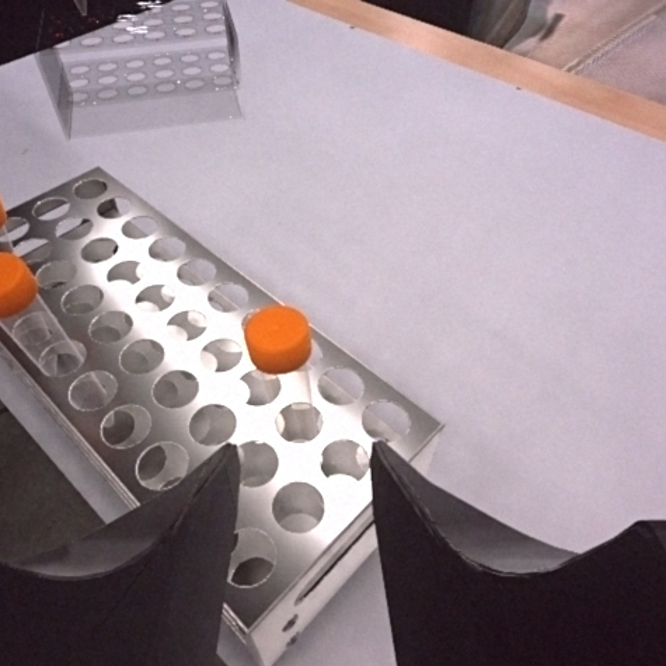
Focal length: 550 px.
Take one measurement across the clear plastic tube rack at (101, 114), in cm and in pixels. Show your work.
Actual size: about 15.7 cm
Edge pixels: (42, 77), (239, 55)
Apparent size = sqrt((239 - 42)^2 + (77 - 55)^2) = 198 px
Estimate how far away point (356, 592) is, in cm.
24.5
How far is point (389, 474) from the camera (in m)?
0.115
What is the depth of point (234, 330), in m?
0.241
